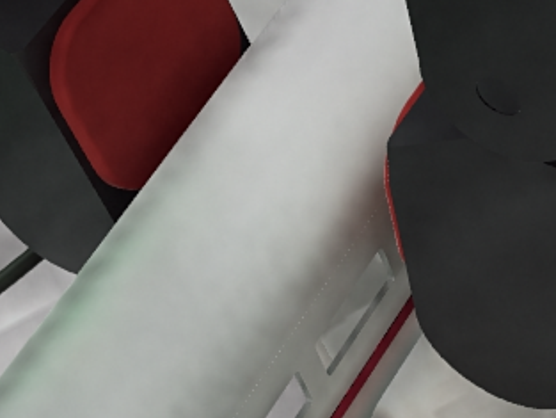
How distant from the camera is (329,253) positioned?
0.356 m

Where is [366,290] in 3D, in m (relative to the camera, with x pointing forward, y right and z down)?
(0.392, 0.013, 0.012)

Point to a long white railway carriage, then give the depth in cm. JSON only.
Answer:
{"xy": [135, 374], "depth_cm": 34.3}

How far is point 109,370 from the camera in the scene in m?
0.344

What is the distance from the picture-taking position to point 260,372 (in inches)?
13.64

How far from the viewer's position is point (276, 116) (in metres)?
0.370

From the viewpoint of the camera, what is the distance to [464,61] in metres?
0.307

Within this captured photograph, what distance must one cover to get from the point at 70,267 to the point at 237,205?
0.048 metres

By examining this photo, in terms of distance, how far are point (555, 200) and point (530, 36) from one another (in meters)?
0.030

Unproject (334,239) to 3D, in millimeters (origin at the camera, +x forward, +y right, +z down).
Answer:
(357, 8, 4)

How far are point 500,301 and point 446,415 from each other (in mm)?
33

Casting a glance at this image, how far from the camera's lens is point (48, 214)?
0.391 metres

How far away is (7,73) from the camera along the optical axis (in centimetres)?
36.8

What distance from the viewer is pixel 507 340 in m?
0.349
